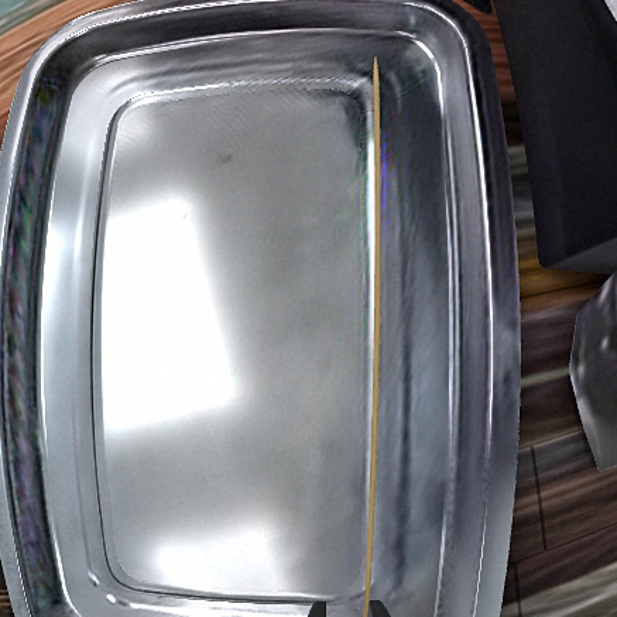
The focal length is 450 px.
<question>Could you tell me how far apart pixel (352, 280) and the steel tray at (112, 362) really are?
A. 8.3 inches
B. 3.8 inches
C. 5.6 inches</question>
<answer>B.</answer>
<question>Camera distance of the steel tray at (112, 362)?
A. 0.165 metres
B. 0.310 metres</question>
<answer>A.</answer>
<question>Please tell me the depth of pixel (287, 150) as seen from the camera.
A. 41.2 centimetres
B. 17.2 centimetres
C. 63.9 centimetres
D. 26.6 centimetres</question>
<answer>B.</answer>
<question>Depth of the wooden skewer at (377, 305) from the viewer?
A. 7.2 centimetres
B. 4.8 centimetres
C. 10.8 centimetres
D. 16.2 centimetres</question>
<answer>D.</answer>
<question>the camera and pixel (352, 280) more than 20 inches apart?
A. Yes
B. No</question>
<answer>B.</answer>
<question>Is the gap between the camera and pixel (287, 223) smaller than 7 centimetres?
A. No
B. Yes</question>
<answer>A.</answer>
